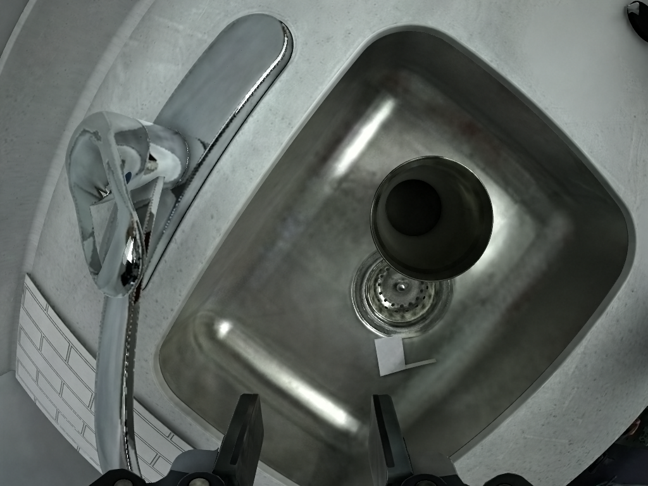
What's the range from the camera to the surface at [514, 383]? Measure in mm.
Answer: 246 millimetres
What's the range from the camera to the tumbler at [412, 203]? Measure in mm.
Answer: 343 millimetres
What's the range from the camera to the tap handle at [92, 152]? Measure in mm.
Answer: 125 millimetres
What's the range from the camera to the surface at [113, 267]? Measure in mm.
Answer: 79 millimetres
